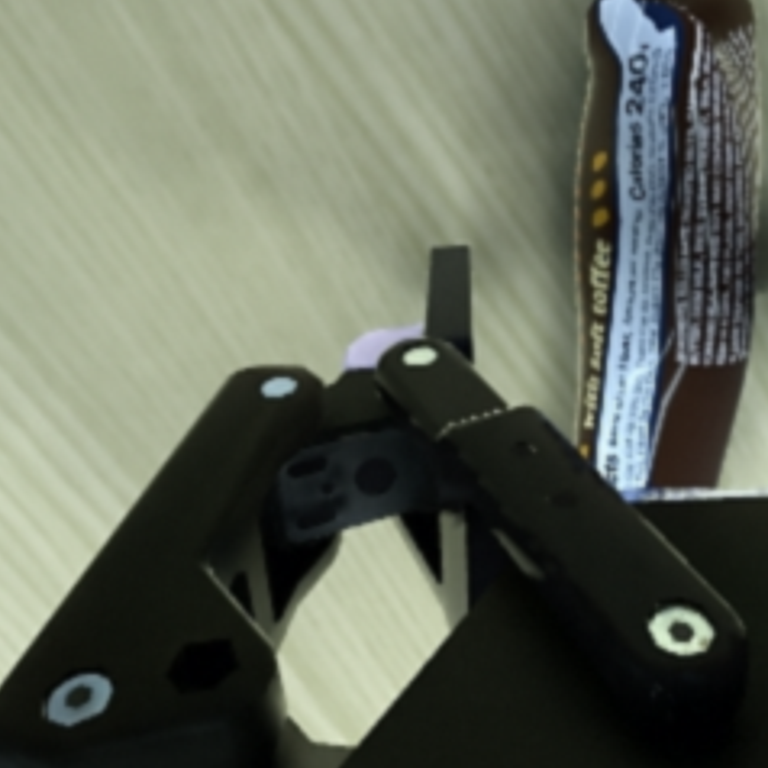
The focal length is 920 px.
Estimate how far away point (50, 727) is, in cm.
7.2
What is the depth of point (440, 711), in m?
0.076
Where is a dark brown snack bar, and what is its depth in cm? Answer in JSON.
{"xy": [695, 69], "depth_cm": 13.9}
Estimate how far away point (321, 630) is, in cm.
21.7
